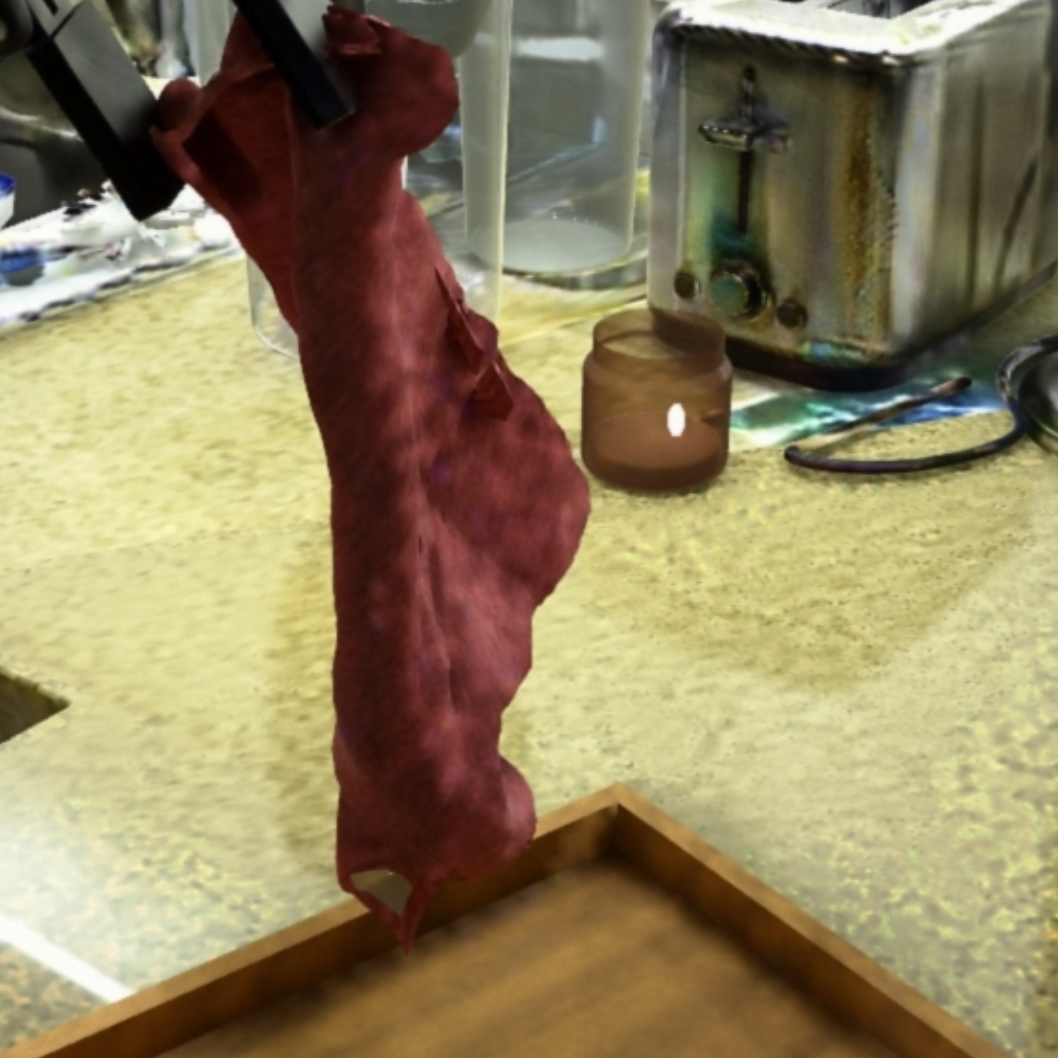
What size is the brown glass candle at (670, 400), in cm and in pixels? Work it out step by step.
Physical span ≈ 6.2 cm
Endpoints: (581, 398), (730, 402)
Span in pixels = sqrt((730 - 581)^2 + (402 - 398)^2) = 149 px
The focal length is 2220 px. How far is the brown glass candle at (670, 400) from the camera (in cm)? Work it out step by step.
Distance = focal length * physical span / span in pixels = 2220 * 6.2 / 149 = 92.4 cm
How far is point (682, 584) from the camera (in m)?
0.859
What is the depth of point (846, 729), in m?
0.767
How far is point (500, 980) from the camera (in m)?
0.635
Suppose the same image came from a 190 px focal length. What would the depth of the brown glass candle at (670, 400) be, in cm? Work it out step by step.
Distance = focal length * physical span / span in pixels = 190 * 6.2 / 149 = 7.9 cm
